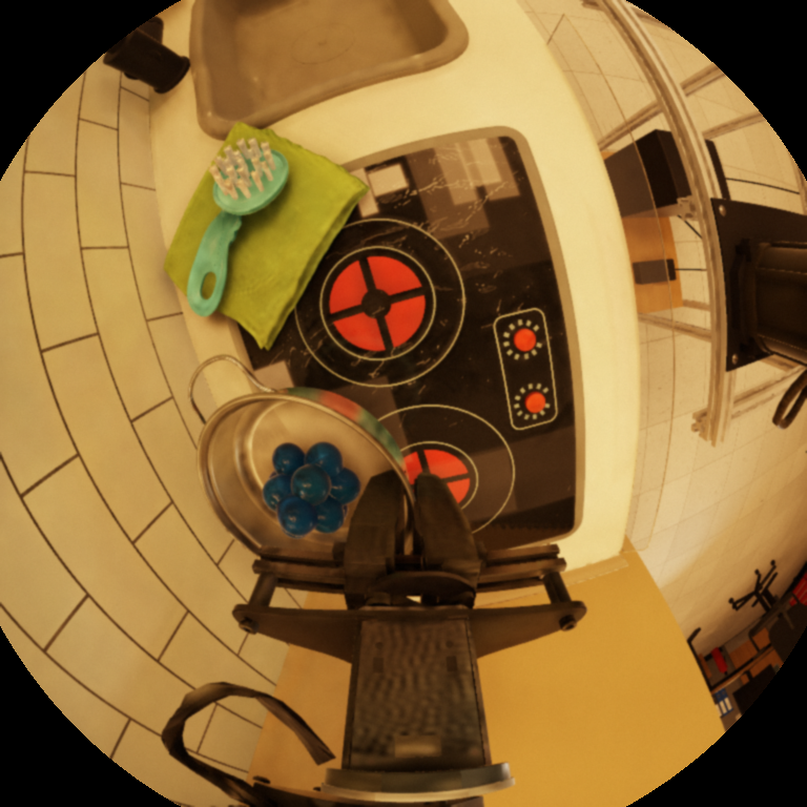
How far does the TCP still need to travel forward to reach the level of the turquoise brush located at (250, 170)?
4.6 cm

Which way and how far, horizontally and vertically, to line the fingers up with the turquoise brush located at (250, 170)?
left: 8.0 cm / up: 15.0 cm

